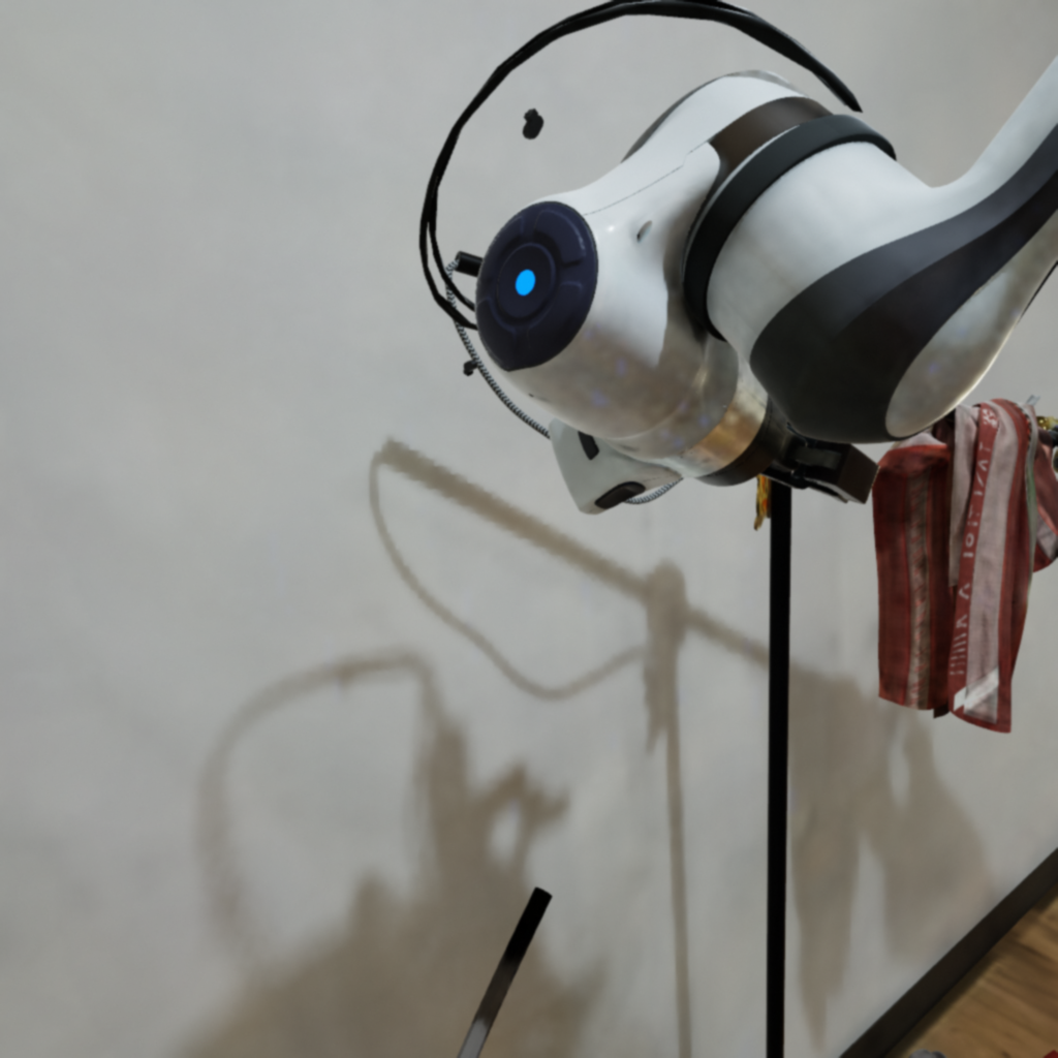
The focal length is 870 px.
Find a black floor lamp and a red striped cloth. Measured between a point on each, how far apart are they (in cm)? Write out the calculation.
Black floor lamp: at (775, 763), depth ≈ 86.2 cm
Red striped cloth: at (948, 540), depth ≈ 92.2 cm
Offset across the image ≈ 29.9 cm
Depth offset = 92.2 - 86.2 = 6.0 cm
Total distance = √(offset across the image² + depth offset²) = √(29.9² + 6.0²) = 30.5 cm
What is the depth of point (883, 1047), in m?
1.468
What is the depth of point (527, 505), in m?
0.870
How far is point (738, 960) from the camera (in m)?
1.188
